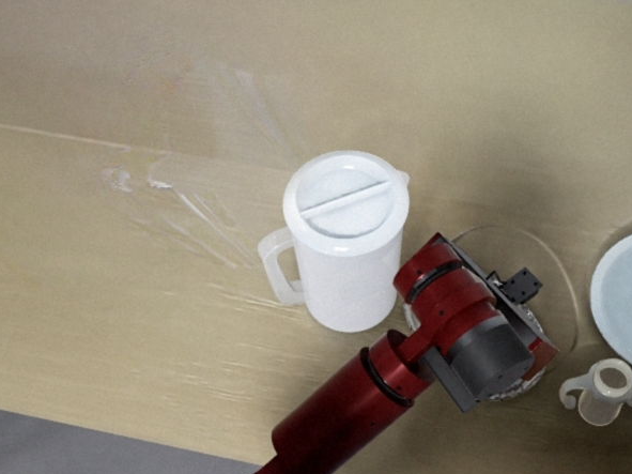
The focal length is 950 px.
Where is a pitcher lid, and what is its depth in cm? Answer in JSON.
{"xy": [367, 204], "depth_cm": 101.7}
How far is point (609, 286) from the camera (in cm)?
115.5
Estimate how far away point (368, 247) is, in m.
0.985
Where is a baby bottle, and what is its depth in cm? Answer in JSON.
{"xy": [614, 379], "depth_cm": 108.6}
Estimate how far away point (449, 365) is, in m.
0.764
